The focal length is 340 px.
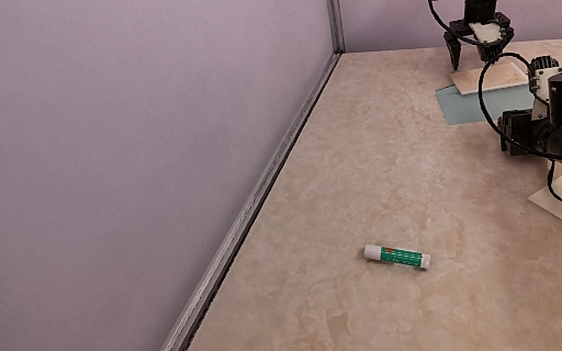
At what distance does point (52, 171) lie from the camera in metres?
0.336

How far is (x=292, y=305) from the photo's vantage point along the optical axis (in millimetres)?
471

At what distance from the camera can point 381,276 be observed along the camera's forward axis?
46.9cm

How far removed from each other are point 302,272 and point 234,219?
191 millimetres

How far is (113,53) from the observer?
1.262 feet

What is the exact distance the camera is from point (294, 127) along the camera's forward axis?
0.829m

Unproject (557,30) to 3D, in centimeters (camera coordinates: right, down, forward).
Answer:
(68.6, -36.2, 84.6)

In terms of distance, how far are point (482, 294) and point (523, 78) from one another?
19.80 inches

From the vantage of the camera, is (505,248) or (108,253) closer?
(108,253)

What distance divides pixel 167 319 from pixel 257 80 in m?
0.451

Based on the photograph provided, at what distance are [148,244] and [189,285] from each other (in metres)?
0.122

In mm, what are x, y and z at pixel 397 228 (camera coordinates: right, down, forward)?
(178, 81, 519)

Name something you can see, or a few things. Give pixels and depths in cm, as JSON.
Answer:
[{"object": "blue envelope", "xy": [469, 103], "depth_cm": 68.7}]

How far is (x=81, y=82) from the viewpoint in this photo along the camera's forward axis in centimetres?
35.5

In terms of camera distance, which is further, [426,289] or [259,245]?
[259,245]

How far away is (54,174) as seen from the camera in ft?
1.110

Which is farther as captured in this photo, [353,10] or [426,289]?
[353,10]

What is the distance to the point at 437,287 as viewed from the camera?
0.440 meters
